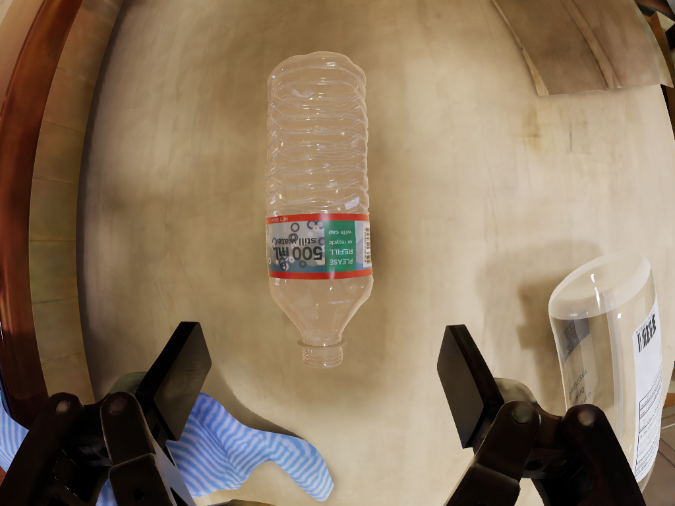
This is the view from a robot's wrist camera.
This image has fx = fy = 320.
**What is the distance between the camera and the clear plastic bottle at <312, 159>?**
~6.4 inches

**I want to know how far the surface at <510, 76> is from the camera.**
~7.5 inches

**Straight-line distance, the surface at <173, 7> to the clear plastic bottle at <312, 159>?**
~13.0 inches

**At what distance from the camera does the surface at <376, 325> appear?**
~8.6 inches

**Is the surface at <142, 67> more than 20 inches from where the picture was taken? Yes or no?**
no

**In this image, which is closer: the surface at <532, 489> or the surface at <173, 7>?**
the surface at <532, 489>

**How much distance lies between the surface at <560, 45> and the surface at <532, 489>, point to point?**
~15.0 inches

